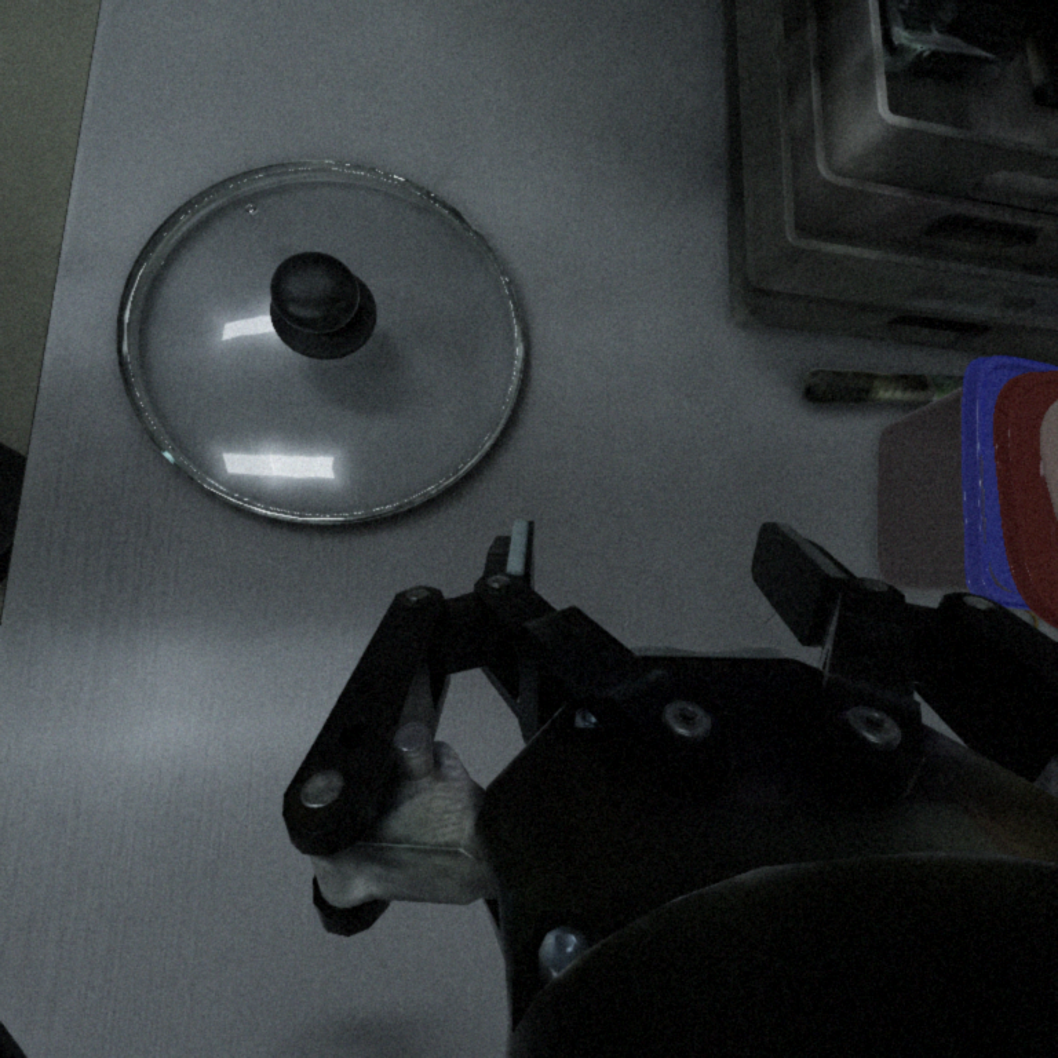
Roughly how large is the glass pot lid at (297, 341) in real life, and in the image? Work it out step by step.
True size ≈ 24.4 cm
Opposite edges: (115, 341), (524, 341)
Size in the image = 524 − 115 = 409 px
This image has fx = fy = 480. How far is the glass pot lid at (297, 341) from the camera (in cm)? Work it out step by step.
Depth = focal length × true size / size in the image = 480 × 24.4 / 409 = 28.6 cm
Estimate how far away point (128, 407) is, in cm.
29.0
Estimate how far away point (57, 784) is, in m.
0.26
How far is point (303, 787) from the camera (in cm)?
6.6
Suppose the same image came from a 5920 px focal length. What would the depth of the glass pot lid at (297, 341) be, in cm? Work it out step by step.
Depth = focal length × true size / size in the image = 5920 × 24.4 / 409 = 353.2 cm
